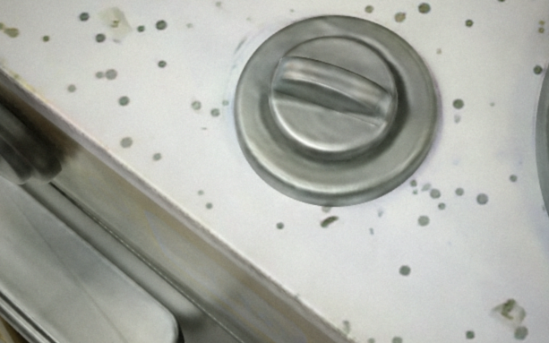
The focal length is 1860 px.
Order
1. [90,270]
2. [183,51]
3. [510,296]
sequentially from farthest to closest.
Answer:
[90,270]
[183,51]
[510,296]

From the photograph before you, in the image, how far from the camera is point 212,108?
49.6 cm

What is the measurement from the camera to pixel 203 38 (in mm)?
504

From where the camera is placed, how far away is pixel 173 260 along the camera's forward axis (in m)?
0.560

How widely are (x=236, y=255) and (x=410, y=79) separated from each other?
0.214 feet

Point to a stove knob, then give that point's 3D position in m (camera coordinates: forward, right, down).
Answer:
[342, 120], at (0.480, 0.018, -0.013)

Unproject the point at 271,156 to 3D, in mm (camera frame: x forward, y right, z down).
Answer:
(483, -1, -4)

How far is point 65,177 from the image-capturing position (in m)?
0.575

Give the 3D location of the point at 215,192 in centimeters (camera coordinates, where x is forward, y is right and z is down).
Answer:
(48.7, -1.5, 0.6)

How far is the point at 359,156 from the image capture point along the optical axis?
481 millimetres

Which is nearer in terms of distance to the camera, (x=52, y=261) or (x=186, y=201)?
(x=186, y=201)

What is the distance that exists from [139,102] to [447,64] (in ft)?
0.272

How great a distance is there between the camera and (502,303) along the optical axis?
471 millimetres

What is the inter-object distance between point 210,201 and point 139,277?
13.1 cm

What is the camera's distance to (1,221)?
2.063ft

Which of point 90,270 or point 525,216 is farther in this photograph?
point 90,270

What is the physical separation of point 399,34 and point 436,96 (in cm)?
2.2

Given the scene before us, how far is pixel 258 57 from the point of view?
49.4 cm
